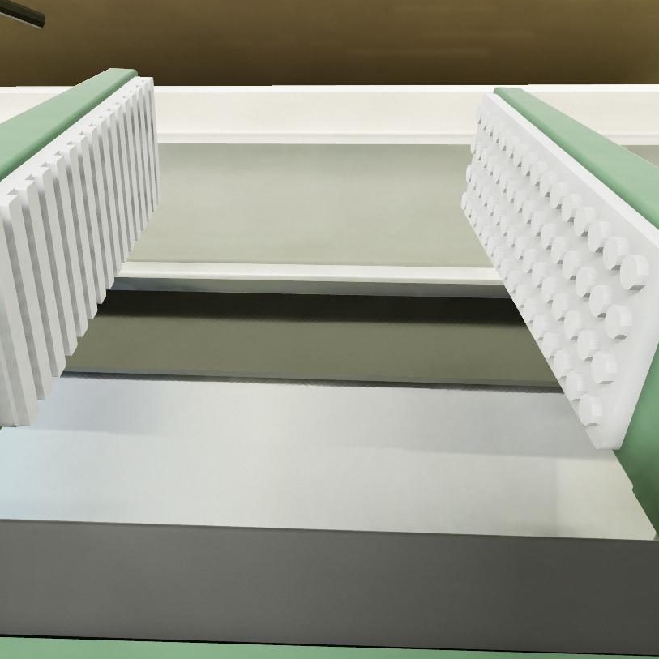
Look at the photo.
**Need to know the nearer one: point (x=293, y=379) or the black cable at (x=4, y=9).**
the black cable at (x=4, y=9)

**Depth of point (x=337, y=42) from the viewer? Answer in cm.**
approx. 27.0 cm

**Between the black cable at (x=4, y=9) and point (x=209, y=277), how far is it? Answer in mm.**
approx. 113 mm

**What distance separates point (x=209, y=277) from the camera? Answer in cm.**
approx. 26.1 cm

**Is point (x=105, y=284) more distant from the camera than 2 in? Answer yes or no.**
yes

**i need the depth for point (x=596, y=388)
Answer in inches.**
approx. 2.7 in

